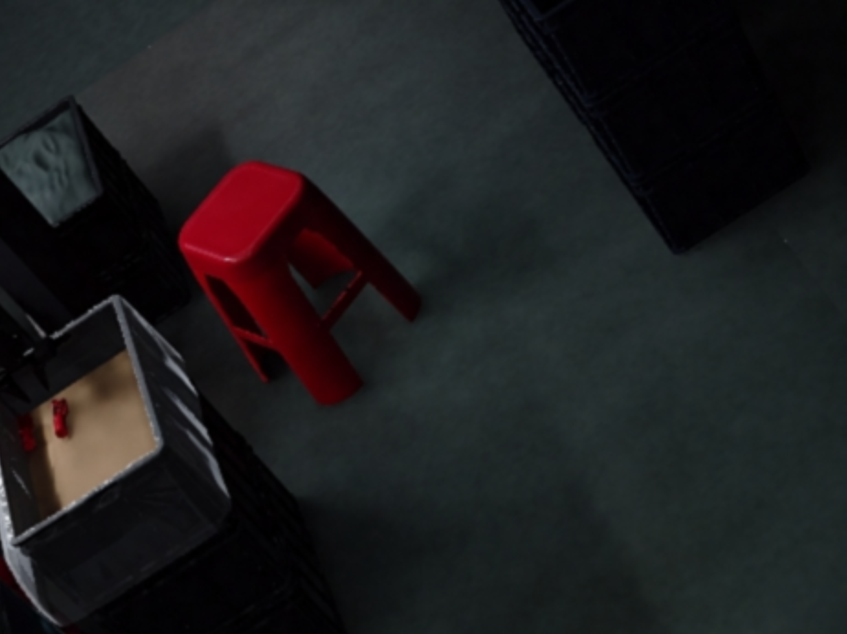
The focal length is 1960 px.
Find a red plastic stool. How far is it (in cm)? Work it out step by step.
Pixel: (259, 200)
Edges: (234, 336), (353, 223)
Apparent size = √((353 − 234)² + (336 − 223)²) = 164 px
Actual size ≈ 42.0 cm
Depth = focal length × actual size / apparent size = 1960 × 42.0 / 164 = 502.0 cm
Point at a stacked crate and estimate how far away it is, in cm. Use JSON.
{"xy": [224, 585], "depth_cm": 404.8}
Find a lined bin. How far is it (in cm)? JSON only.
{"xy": [81, 572], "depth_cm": 388.5}
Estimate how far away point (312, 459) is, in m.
4.700
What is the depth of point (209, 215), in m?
4.663
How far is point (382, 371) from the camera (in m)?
4.766
